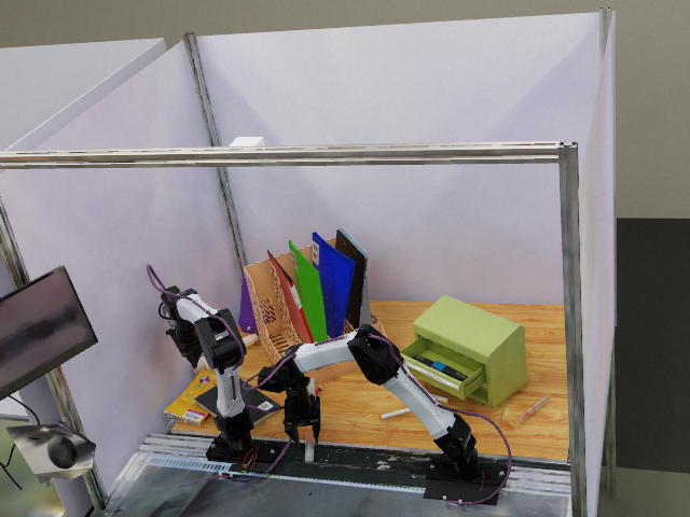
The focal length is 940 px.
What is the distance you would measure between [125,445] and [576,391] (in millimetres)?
1317

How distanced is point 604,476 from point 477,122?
1.421 m

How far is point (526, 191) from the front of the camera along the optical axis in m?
2.788

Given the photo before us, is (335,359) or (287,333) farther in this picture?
(287,333)

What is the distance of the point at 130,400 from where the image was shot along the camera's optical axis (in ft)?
8.527

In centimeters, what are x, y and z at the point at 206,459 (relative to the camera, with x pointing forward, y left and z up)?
(255.3, 37.5, -54.5)

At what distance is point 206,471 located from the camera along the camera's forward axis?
2505mm

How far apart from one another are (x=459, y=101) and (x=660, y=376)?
1.686 metres

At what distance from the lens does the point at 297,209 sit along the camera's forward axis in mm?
3057

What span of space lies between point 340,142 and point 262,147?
1.140 m

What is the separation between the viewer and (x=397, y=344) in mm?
2896

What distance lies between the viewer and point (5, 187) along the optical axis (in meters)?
2.088

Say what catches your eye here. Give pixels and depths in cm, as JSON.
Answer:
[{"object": "orange file organizer", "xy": [257, 283], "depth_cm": 293.1}, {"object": "green drawer box", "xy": [461, 340], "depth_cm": 254.3}, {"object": "yellow book", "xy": [187, 415], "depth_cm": 270.9}]

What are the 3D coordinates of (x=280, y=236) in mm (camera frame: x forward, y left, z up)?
(3131, 213, 73)

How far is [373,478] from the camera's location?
238.4 centimetres

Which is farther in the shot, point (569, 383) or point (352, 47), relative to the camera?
point (352, 47)

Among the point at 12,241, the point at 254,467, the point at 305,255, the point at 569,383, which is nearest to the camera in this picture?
the point at 569,383

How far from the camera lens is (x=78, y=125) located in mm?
2338
